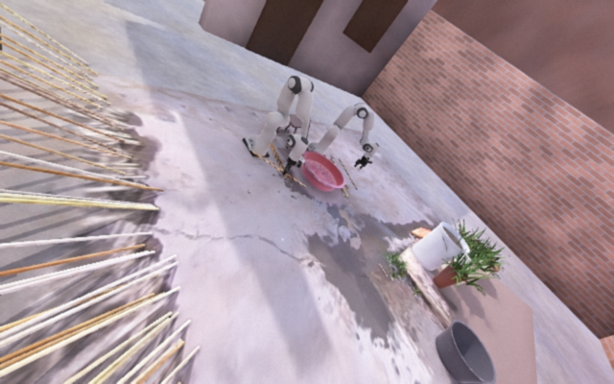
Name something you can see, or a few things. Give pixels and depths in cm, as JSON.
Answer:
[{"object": "grey tub", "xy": [464, 346], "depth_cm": 191.9}, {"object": "white container", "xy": [426, 247], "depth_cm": 238.0}, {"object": "wooden stick", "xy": [27, 354], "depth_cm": 64.4}]

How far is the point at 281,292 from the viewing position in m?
1.40

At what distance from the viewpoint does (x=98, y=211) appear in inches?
44.86

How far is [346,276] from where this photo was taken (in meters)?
1.78

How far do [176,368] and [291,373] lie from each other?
50.2 centimetres

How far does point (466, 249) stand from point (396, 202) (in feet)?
3.44

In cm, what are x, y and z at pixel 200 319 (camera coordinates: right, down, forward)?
(-45.1, 54.0, 108.5)

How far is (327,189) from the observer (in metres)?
2.33

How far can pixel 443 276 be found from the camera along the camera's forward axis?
2.26 metres

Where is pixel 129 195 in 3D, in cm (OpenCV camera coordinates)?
(-88.5, 1.7, 127.6)

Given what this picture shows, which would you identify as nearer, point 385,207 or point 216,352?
point 216,352

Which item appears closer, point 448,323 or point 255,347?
point 255,347

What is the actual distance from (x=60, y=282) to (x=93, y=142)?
72.5cm

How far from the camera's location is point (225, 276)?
127.5cm

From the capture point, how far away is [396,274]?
2158 millimetres

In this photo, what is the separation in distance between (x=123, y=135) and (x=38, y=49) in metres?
0.81

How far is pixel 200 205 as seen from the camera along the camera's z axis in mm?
1475

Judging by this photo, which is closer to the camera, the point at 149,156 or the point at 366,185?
the point at 149,156
